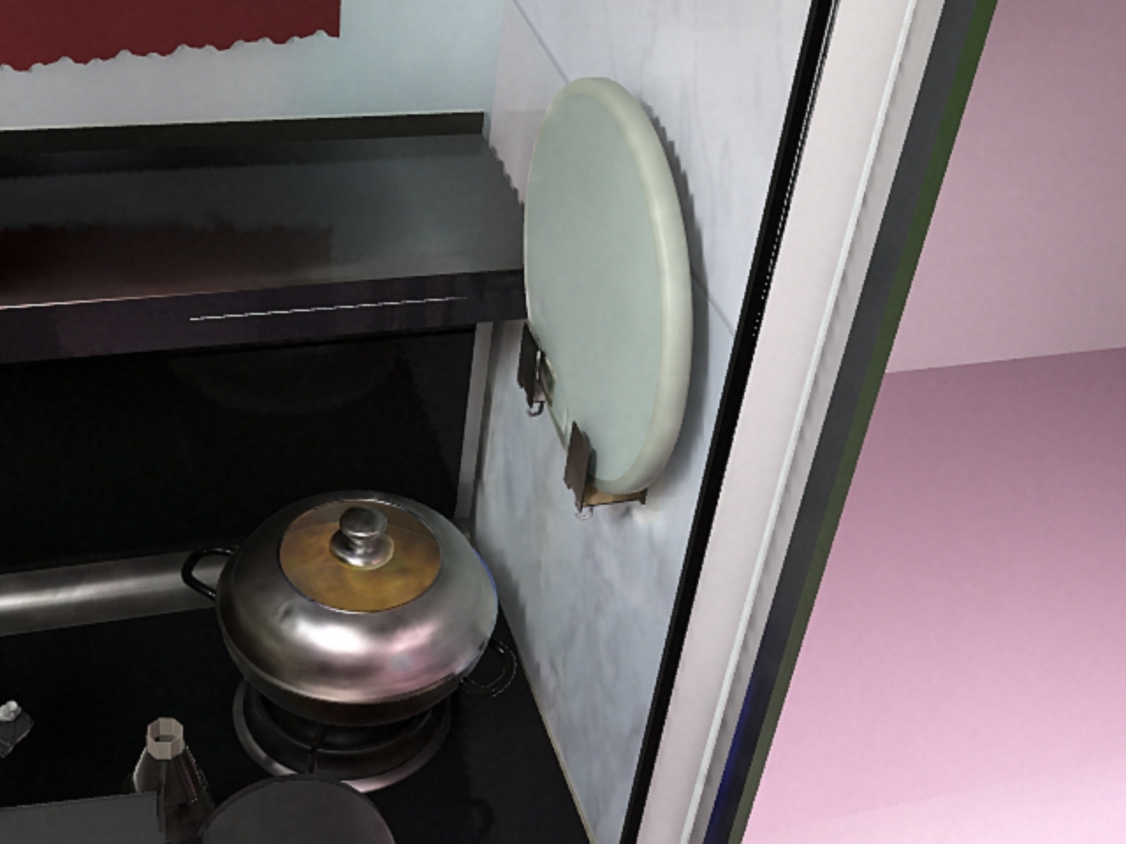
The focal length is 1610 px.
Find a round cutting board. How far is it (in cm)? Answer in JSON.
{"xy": [595, 356], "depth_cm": 130.0}
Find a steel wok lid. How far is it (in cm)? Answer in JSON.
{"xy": [416, 616], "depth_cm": 149.5}
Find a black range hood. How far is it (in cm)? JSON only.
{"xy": [398, 222], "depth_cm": 150.1}
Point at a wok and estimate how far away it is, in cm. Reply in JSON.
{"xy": [403, 711], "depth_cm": 150.8}
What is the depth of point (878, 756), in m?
2.755
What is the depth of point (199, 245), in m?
1.428
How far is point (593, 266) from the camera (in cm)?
128.1
